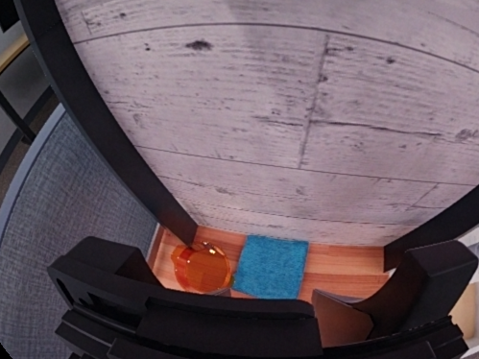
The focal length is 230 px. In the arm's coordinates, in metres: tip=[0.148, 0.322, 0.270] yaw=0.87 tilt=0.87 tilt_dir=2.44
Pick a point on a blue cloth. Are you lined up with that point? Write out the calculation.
Blue cloth: at (255, 272)
Going straight down, the gripper lands at: (270, 293)
Gap right in the image: about -0.022 m
Gap up in the image: about 0.032 m
Image right, in the arm's axes = (cos(yaw), sin(yaw)) = (cos(0.87), sin(0.87)) = (0.645, 0.764)
Image up, in the arm's axes = (-sin(yaw), cos(yaw)) = (-0.764, 0.645)
Move = gap right * image right + gap up * image up = -0.022 * (0.645, 0.764) + 0.032 * (-0.764, 0.645) = (-0.039, 0.004) m
Target = tip + move = (0.148, 0.322) + (-0.039, 0.004) = (0.109, 0.326) m
Length of the move = sqrt((-0.039)^2 + 0.004^2) = 0.039 m
Lined up (within 0.02 m)? 0.039 >= 0.02, so no
